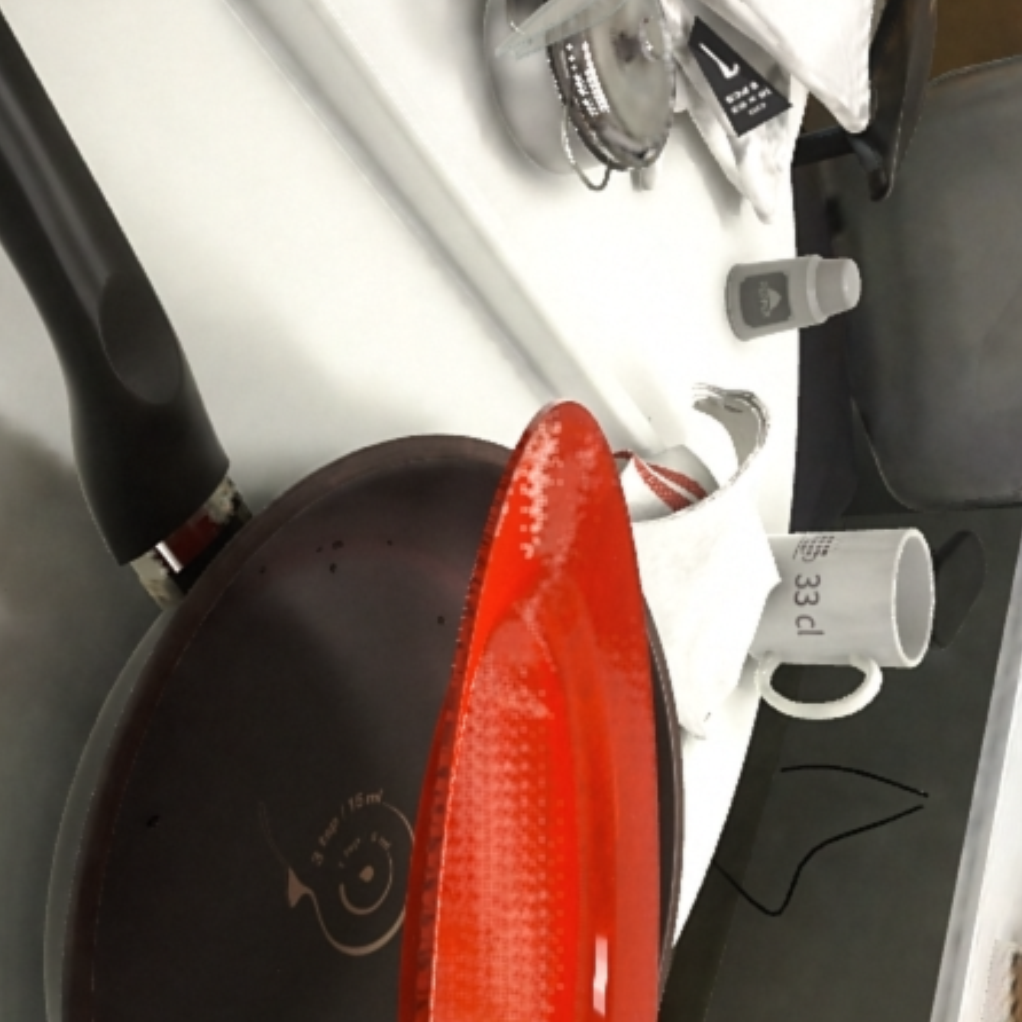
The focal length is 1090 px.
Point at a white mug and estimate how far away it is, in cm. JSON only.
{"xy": [885, 608], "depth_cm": 61.8}
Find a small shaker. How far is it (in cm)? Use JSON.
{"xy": [789, 294], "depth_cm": 63.5}
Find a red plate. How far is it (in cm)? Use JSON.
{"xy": [509, 784], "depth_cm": 25.7}
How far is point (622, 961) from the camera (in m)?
0.355
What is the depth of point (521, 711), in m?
0.268
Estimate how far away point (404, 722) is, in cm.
42.6
